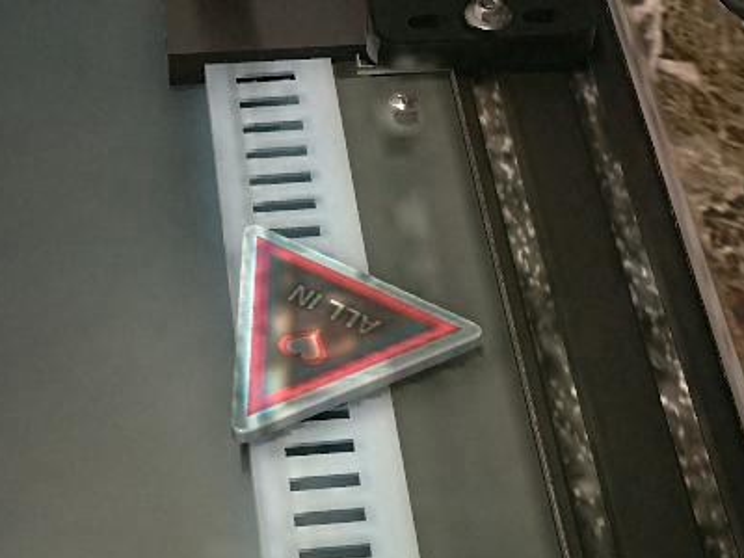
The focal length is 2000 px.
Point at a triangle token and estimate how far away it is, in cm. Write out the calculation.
Pixel: (285, 352)
Endpoints: (236, 333), (474, 348)
Size in the image = √((474 − 236)² + (348 − 333)²) = 238 px
Real size ≈ 6.3 cm
Depth = focal length × real size / size in the image = 2000 × 6.3 / 238 = 52.9 cm
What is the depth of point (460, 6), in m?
0.609
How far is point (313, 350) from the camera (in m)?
0.525
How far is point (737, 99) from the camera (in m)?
0.605
